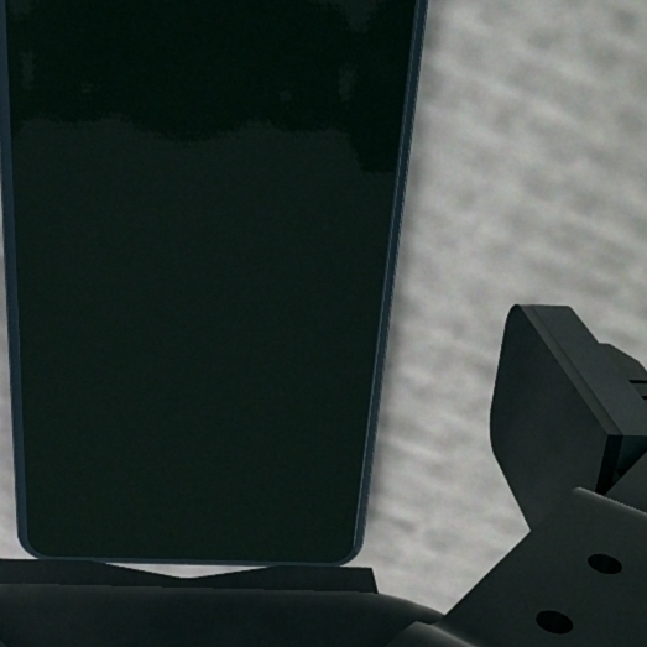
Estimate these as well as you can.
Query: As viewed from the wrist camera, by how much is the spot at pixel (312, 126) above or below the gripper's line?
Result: up 16 mm
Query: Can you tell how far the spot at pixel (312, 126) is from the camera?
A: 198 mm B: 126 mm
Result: A
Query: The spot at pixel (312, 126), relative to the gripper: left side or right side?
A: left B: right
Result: B
